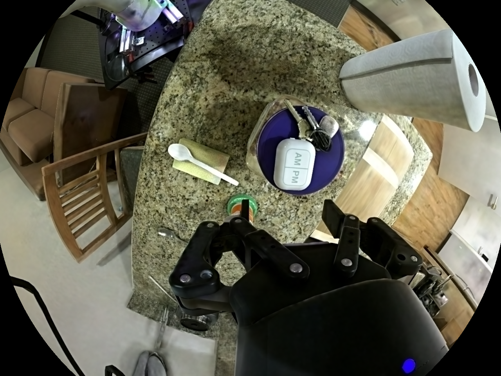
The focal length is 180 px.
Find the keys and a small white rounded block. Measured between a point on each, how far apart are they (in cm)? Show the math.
Keys: at (329, 127), depth: about 18.8 cm
Small white rounded block: at (292, 173), depth: about 19.2 cm
Difference in the image plane: about 7.4 cm
Depth difference = 19.2 - 18.8 = 0.4 cm
Straight-line distance = sqrt(difference in the image plane^2 + depth difference^2) = sqrt(7.4^2 + 0.4^2) = 7.4 cm
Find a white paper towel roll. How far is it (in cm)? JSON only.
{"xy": [404, 72], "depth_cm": 13.5}
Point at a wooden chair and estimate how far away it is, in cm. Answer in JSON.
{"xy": [125, 165], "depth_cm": 72.4}
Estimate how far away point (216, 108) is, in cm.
33.9
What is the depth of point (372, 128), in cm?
34.7
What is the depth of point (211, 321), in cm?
53.7
